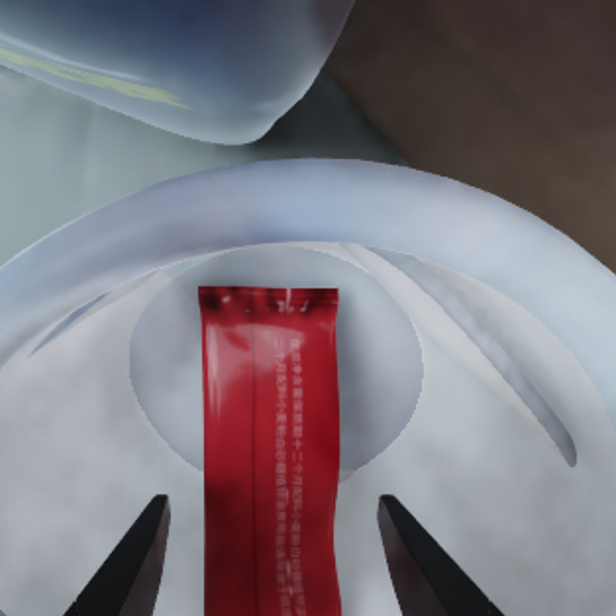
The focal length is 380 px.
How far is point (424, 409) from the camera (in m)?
0.155
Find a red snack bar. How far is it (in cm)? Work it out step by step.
Pixel: (279, 460)
Edges: (204, 474), (339, 473)
Span in pixels = sqrt((339 - 204)^2 + (474 - 473)^2) = 135 px
Real span ≈ 4.4 cm
Distance from the camera = focal length * real span / span in pixels = 380 * 4.4 / 135 = 12.4 cm
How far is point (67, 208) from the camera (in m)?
0.144
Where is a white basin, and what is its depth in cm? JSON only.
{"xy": [420, 277], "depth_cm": 8.8}
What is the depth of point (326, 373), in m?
0.123
